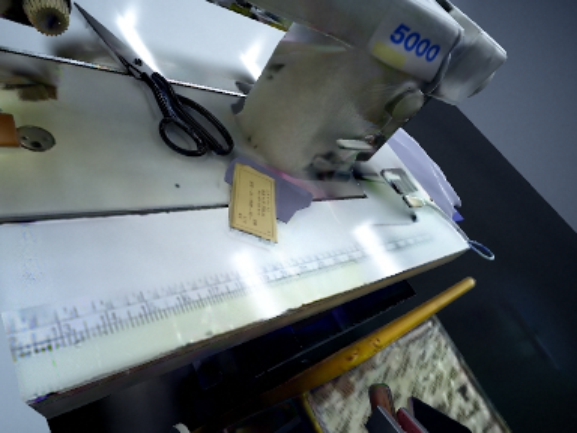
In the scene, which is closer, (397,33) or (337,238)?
(397,33)

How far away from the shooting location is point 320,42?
13.30 inches

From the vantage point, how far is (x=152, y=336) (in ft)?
0.740

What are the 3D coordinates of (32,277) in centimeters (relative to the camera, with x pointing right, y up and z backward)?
(-15.1, -3.6, -20.6)

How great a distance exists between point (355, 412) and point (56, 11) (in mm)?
591

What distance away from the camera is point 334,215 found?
1.417ft

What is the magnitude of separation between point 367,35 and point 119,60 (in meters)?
0.257

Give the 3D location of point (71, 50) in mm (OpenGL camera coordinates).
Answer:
(-213, 163, -345)

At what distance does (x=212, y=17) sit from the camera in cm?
59.0

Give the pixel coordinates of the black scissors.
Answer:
(203, 134)

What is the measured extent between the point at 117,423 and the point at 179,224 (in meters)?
0.752

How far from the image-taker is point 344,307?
1443 mm

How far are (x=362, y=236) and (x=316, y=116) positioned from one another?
15.5 cm

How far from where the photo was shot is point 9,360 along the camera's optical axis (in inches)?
6.94

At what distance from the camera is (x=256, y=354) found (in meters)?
0.924

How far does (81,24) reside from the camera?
379mm

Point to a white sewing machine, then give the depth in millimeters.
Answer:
[419,45], 352 millimeters

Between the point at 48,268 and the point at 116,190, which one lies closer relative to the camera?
the point at 48,268

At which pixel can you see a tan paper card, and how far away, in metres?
(257, 212), 0.351 metres

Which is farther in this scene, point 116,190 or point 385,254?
point 385,254
